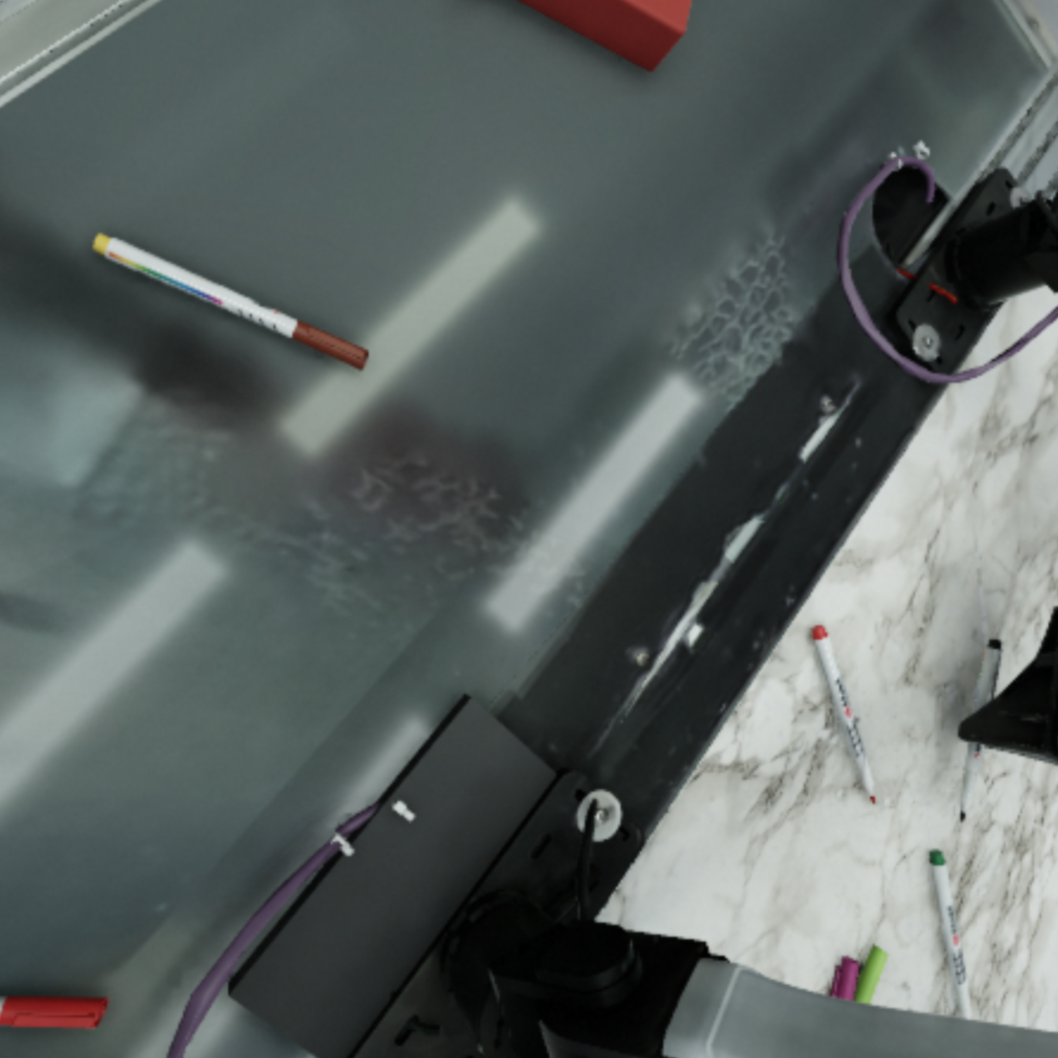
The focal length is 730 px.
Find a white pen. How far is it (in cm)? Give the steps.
Position in the image: (845, 719)
Edge pixels: (816, 625), (874, 799)
Span in the image = √((874 - 816)² + (799 - 625)²) = 183 px
Real span ≈ 13.5 cm
Depth = focal length × real span / span in the image = 730 × 13.5 / 183 = 53.9 cm
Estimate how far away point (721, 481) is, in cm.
50.0
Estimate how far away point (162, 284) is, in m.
0.377
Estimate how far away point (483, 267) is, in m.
0.446
